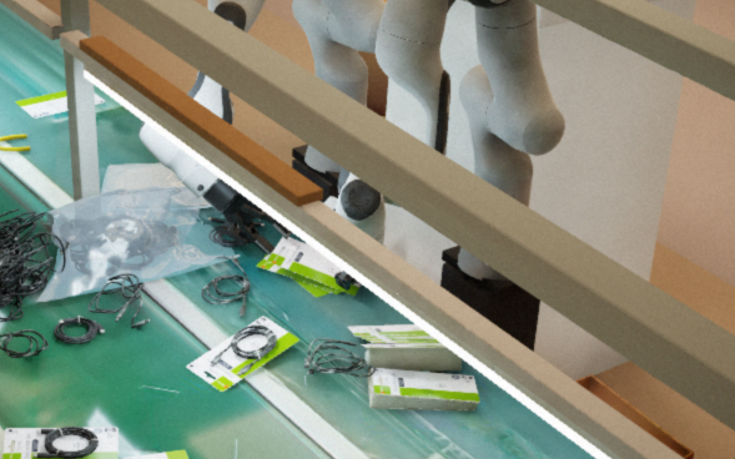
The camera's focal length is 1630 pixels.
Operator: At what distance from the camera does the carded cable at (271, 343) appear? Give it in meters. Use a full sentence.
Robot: In camera coordinates, the carded cable at (271, 343) has a depth of 2.85 metres.
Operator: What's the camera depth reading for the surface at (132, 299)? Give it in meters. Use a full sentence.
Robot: Seen from the camera, the surface at (132, 299) lies at a depth of 2.94 metres.
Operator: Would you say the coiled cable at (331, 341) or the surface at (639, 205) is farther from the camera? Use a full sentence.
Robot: Of the coiled cable at (331, 341) and the surface at (639, 205), the more distant from the viewpoint is the surface at (639, 205).
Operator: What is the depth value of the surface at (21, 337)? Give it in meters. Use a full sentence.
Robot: The estimated depth of the surface at (21, 337) from the camera is 2.89 metres.
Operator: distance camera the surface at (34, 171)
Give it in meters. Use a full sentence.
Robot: Along the camera's viewing axis, the surface at (34, 171) is 3.43 metres out.
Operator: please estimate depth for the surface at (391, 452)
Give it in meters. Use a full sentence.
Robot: The surface at (391, 452) sits 2.65 metres from the camera.
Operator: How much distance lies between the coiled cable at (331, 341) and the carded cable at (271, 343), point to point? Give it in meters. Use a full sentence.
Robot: The segment joining the coiled cable at (331, 341) and the carded cable at (271, 343) has a length of 0.10 metres.
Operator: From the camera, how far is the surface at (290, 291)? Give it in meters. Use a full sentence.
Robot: In this image, the depth of the surface at (290, 291) is roughly 3.07 metres.
